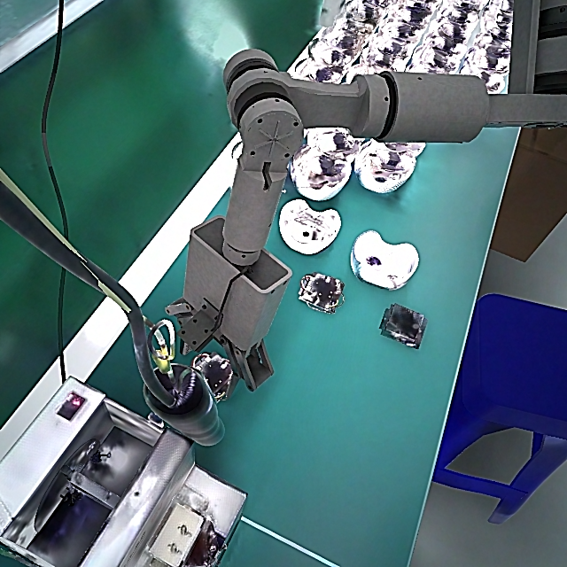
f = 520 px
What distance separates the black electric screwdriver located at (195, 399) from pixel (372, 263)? Around 47.6 centimetres
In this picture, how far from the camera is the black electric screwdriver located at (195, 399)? Around 34.0 centimetres
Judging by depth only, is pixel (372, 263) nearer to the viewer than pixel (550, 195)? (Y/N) Y
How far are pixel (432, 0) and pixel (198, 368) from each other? Around 102.9 centimetres
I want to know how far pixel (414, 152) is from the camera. Around 87.4 centimetres
